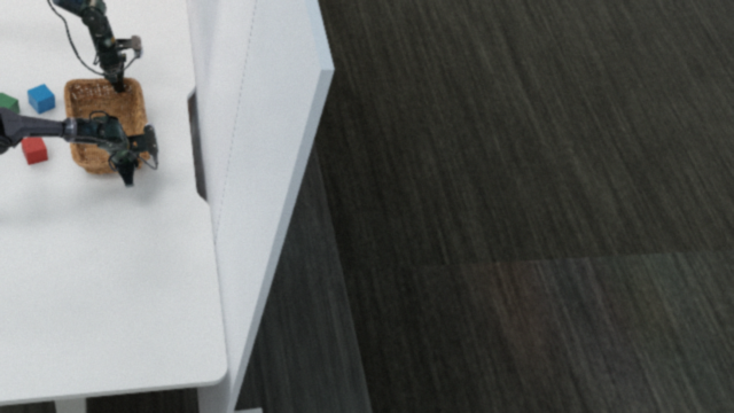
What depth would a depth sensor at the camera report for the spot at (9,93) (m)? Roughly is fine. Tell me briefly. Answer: That's 2.1 m.
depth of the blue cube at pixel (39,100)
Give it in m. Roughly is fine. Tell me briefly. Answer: About 2.1 m.
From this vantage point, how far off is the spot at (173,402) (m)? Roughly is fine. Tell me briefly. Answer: Looks like 2.5 m.
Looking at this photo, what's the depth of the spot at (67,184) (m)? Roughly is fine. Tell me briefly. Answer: 2.0 m.
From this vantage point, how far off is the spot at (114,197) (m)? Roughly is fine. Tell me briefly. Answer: Somewhere near 2.0 m.
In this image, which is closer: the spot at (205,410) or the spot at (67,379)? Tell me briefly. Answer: Pretty sure it's the spot at (67,379).
